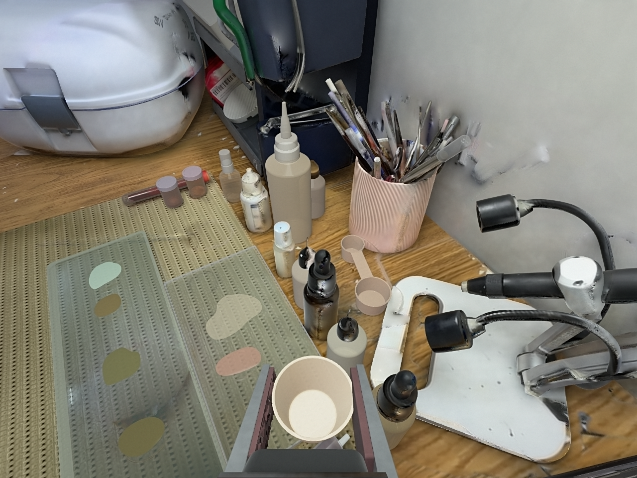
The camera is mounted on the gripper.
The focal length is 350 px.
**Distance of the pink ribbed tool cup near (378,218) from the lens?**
34.7 cm

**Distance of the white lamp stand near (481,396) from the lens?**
27.1 cm

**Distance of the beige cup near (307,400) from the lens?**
18.3 cm

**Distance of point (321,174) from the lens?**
43.2 cm

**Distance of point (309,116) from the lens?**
40.6 cm

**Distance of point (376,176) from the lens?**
31.3 cm

